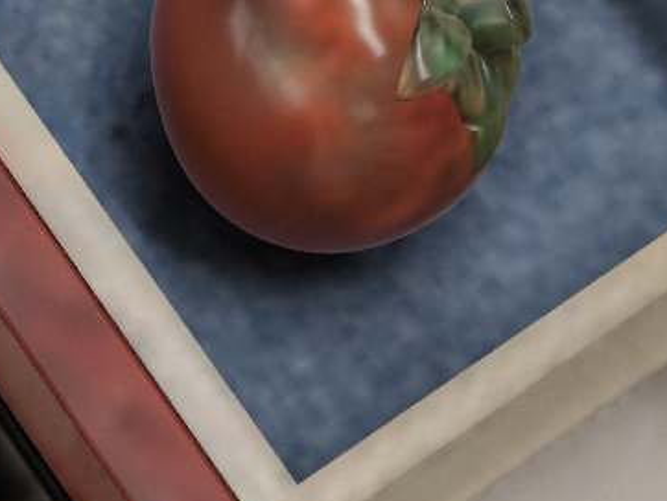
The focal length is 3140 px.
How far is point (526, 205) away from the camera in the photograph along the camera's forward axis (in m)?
0.371

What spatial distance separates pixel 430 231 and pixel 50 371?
74 millimetres

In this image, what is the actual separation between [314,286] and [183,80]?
35mm

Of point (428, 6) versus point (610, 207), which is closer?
point (428, 6)

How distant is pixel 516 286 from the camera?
367mm

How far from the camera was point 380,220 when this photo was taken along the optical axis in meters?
0.342

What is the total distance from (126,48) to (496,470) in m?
0.069

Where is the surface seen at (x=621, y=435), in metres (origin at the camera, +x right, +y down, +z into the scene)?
(0.037, 0.024, 0.410)

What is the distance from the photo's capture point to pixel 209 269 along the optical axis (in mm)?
356

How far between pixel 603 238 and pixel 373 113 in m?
0.050

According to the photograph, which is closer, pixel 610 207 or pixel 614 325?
pixel 614 325

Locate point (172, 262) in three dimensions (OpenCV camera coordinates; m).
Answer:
(-0.018, 0.001, 0.355)

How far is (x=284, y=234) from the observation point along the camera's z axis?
0.344 metres

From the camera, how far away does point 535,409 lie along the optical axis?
1.122ft

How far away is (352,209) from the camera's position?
1.110 ft

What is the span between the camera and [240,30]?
0.333 meters
